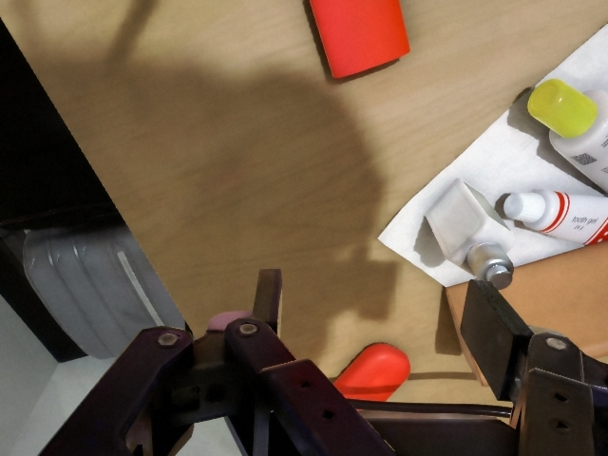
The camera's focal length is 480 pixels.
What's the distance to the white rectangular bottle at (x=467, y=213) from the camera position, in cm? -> 26.2 centimeters
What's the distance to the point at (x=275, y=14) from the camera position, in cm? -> 24.4 centimeters
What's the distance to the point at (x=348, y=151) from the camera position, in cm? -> 28.3 centimeters
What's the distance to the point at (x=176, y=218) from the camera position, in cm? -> 30.4 centimeters
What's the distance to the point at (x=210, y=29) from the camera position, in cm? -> 24.8 centimeters
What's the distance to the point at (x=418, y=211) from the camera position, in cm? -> 30.1 centimeters
